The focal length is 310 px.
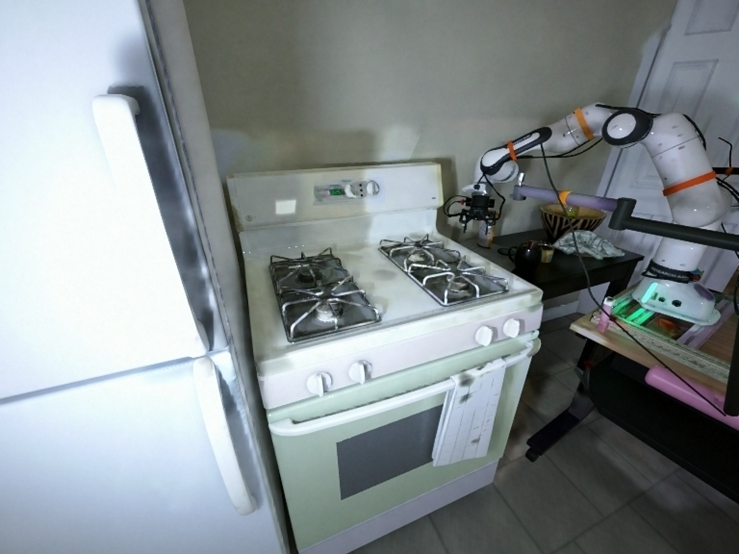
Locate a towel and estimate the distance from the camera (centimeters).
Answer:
(470,438), 90.1 centimeters

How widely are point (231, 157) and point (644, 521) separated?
203.0cm

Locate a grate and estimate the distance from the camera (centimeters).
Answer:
(347, 274), 92.8 centimeters

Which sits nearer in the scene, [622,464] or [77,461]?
[77,461]

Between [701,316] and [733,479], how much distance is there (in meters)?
0.47

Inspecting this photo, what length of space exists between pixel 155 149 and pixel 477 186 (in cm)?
122.0

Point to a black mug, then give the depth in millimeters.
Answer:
(529, 262), 1312 millimeters

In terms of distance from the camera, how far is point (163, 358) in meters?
0.44

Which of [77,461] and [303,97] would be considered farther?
[303,97]

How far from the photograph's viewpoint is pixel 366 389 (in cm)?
72.8

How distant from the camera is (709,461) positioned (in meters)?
0.76

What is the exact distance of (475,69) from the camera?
4.346ft

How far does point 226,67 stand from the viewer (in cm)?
101.6

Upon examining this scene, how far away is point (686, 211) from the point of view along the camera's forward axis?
2.914 feet

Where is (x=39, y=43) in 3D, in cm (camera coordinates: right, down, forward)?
(-29.2, -20.7, 27.8)

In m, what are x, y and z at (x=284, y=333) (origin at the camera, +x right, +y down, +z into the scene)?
(-0.195, 0.129, 0.720)

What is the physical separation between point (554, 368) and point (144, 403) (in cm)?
205.0

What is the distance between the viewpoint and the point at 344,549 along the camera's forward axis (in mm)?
1029

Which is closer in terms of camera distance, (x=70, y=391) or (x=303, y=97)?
(x=70, y=391)

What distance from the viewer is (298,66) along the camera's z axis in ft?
3.57
